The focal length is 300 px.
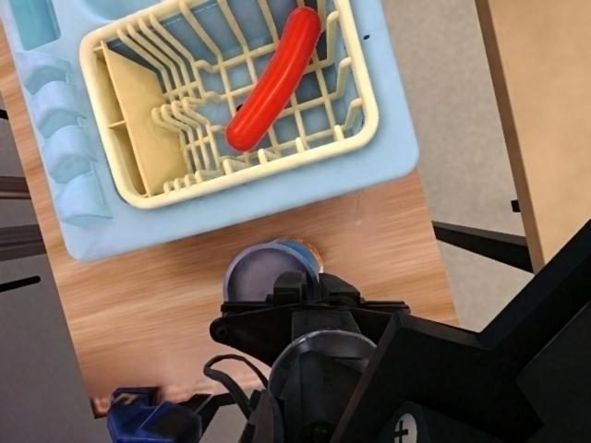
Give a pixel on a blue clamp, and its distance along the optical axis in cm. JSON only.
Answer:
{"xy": [134, 410], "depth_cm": 27.3}

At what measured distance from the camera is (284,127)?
0.250 m

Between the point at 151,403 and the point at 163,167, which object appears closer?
the point at 163,167

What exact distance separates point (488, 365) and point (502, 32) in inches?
13.99

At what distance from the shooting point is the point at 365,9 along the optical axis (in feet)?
0.608

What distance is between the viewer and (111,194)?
0.713ft

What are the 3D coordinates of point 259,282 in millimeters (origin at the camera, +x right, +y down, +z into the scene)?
(-26, 43, 209)

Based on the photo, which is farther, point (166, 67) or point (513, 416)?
point (166, 67)

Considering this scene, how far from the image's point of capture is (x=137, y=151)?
0.206 metres

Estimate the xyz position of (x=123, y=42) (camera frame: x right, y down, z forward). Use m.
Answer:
(-0.125, -0.129, 0.214)

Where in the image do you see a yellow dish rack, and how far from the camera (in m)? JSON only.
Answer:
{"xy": [162, 158], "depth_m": 0.223}

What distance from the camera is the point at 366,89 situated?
0.587 feet

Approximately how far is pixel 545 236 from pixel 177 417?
0.376 metres

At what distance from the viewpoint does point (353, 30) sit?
0.178 m

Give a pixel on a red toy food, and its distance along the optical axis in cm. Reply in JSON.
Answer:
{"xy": [259, 120], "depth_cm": 21.9}

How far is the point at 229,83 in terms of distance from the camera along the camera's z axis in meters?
0.249

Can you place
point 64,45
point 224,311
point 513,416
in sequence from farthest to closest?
point 64,45
point 224,311
point 513,416

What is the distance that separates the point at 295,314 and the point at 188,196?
11.6 centimetres

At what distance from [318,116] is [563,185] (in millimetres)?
239

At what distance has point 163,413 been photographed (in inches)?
10.32
